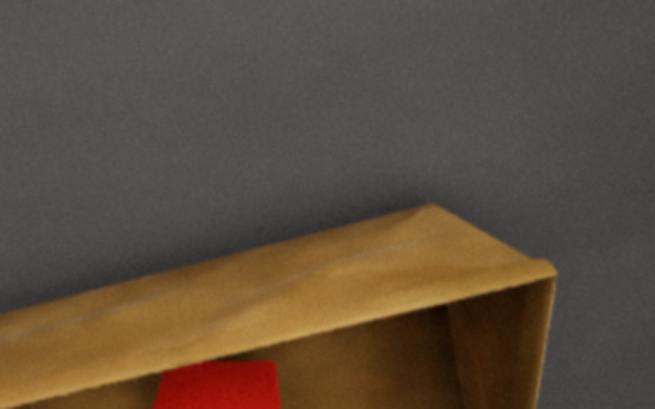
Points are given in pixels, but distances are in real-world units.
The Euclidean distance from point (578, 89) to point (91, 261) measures 12.9cm.
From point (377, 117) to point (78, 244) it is 8.4cm.
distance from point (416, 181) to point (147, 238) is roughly 7.2cm
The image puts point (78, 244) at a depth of 12.5cm.
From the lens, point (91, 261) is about 12.7cm away.
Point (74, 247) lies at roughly 12.5cm from the camera.
